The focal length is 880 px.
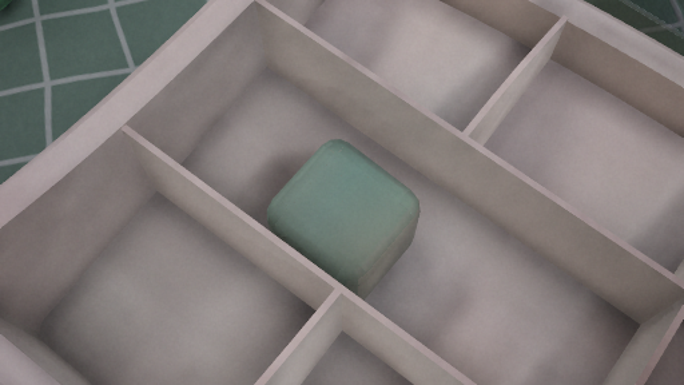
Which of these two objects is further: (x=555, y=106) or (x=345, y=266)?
(x=555, y=106)

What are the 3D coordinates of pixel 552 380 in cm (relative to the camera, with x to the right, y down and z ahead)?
(5.0, 4.4, 20.7)

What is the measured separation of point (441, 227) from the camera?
0.22 metres

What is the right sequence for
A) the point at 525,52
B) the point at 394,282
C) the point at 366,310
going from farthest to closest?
the point at 525,52 → the point at 394,282 → the point at 366,310

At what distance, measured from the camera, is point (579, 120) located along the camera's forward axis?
0.753ft

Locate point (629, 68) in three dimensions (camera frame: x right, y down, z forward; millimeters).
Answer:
(72, -31, 219)

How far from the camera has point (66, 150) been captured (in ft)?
0.59

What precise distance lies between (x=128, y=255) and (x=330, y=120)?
6.2 cm

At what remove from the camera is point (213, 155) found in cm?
22.7

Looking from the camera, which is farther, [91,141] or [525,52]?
[525,52]

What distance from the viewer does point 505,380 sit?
0.678 ft

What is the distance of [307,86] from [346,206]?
4.8cm

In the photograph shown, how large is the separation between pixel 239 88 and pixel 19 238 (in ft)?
0.24

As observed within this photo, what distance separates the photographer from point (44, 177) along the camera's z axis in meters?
0.18

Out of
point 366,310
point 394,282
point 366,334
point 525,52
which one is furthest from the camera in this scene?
point 525,52

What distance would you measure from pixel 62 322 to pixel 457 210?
0.10 meters

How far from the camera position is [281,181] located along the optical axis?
0.736 feet

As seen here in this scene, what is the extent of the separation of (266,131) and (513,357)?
0.08 metres

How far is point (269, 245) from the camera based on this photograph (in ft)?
0.60

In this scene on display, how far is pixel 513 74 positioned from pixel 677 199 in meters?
0.06

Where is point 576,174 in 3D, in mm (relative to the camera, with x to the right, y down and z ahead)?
(60, -5, 224)

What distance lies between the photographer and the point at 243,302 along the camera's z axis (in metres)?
0.21

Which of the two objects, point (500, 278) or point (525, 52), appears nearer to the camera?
point (500, 278)
